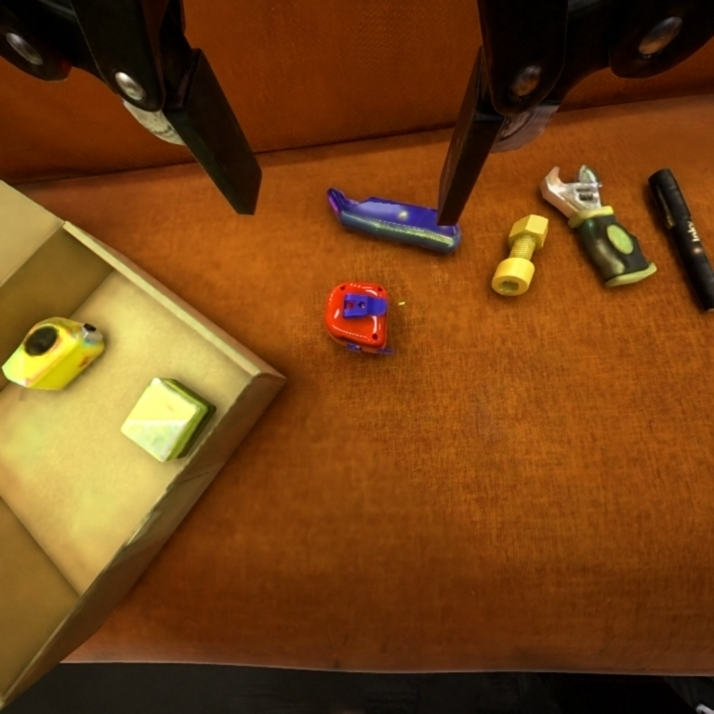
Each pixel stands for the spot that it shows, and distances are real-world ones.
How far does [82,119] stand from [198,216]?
152mm

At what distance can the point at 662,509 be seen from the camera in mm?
178

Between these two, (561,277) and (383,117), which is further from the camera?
(383,117)

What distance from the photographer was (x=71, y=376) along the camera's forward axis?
0.228 meters

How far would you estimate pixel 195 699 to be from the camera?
56.1cm

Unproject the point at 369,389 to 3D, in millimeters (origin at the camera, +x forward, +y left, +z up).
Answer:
(212, -11, -28)

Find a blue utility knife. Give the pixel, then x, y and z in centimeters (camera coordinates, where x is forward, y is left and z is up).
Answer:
(366, 216), at (22.9, -0.9, 13.5)

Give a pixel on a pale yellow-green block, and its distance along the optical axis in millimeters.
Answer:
(173, 426), 193 millimeters

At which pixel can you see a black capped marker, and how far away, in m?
(673, 202), 0.211 m

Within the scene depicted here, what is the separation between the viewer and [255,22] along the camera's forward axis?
0.670 ft

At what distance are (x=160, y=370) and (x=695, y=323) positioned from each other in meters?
0.476

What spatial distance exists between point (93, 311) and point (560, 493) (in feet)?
1.521

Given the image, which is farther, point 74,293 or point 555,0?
point 74,293

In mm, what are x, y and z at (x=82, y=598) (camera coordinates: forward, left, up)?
(146, 169, -148)

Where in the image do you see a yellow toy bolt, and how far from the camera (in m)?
(511, 278), 0.196 m

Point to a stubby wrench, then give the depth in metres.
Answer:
(599, 244), 0.206 metres

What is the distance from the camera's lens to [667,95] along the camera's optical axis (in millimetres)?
261

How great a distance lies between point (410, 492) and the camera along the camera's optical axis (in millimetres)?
193

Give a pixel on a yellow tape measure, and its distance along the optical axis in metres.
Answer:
(45, 347), 0.214 metres

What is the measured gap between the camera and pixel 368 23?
20.7 cm

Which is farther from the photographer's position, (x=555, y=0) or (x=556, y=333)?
(x=556, y=333)

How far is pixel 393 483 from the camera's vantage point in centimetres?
19.5

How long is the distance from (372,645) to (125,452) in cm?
26.7
